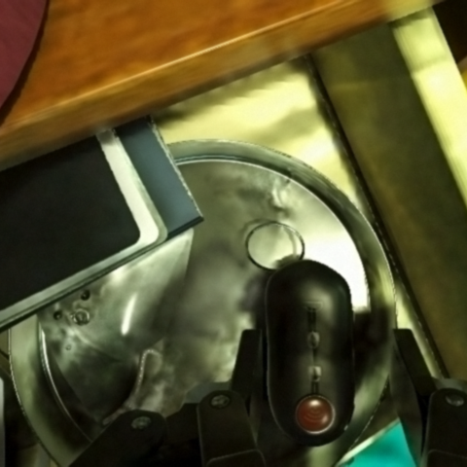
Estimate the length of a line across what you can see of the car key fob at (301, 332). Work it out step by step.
Actual span ≈ 3.4 cm
Edges: (267, 338), (354, 324)
Span in the image = √((354 − 267)² + (338 − 324)²) = 88 px
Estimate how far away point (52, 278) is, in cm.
12.6
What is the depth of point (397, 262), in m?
0.197
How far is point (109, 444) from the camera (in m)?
0.110
